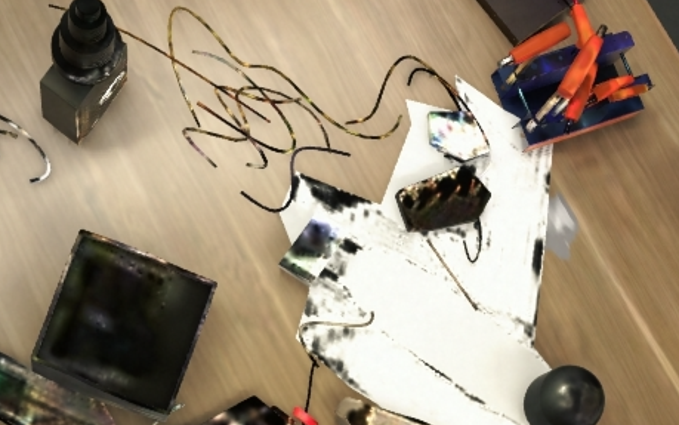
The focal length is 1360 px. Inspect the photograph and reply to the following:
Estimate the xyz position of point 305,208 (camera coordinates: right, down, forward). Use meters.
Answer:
(-0.047, -0.006, 1.874)

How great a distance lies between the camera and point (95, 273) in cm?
170.6

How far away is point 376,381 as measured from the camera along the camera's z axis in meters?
1.831

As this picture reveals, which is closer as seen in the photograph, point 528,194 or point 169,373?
point 169,373

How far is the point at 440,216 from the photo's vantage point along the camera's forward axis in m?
1.884

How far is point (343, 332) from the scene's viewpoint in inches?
72.43

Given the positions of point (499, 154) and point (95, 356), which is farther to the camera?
point (499, 154)

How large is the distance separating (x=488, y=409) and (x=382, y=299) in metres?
0.207

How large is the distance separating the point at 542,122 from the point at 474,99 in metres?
0.105

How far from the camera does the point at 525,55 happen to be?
1739 mm

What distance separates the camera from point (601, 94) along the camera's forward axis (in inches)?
69.87

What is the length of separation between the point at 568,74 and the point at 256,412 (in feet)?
1.940

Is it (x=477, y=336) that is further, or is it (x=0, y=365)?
(x=477, y=336)

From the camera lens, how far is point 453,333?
1867mm

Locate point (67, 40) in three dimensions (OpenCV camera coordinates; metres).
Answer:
(-0.324, -0.204, 1.621)

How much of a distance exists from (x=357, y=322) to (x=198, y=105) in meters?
0.369

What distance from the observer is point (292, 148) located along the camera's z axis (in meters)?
1.889
